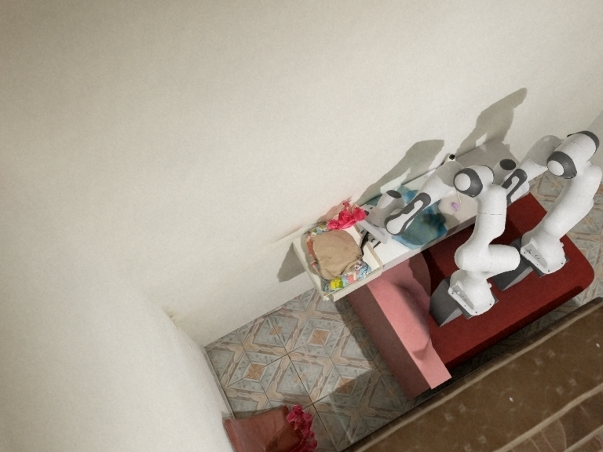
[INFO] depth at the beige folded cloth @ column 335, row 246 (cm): 237
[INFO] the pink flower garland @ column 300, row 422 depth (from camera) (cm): 295
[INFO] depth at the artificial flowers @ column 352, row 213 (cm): 232
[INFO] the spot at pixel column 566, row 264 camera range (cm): 287
